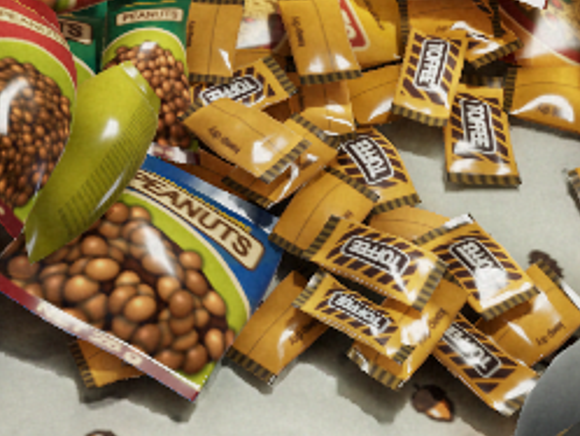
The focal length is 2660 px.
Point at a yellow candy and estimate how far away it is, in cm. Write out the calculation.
Location: (485, 155)
Edge pixels: (445, 132), (508, 128)
Apparent size = sqrt((508 - 445)**2 + (132 - 128)**2) = 63 px
Physical size ~ 2.8 cm
Depth = focal length * physical size / apparent size = 2660 * 2.8 / 63 = 118.2 cm
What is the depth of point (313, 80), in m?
1.090
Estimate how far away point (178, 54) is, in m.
1.095
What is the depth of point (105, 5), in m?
1.138
